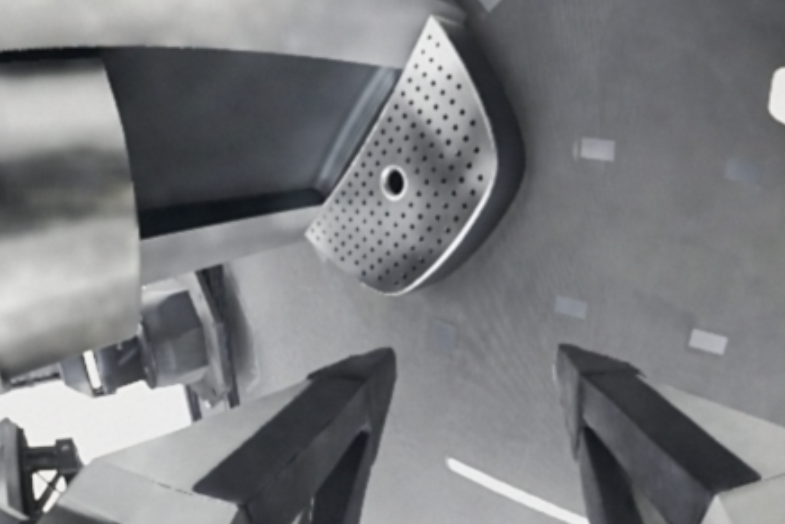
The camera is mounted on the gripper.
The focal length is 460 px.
Which of the surface at (144, 108) and the surface at (478, 515) is closer to the fingertips?
surface at (144, 108)
If the gripper were to line up with the surface at (81, 101), would it shift left or right?
left
What is the depth gap between the gripper fingertips and the surface at (81, 101), along the approach direction only? (Unit: centimetres) Roughly is fine.
2
Relative to the claw's center line in the wrist camera, how far up or down is the surface at (81, 101)? (Unit: centimetres) Roughly is fine.
7 up
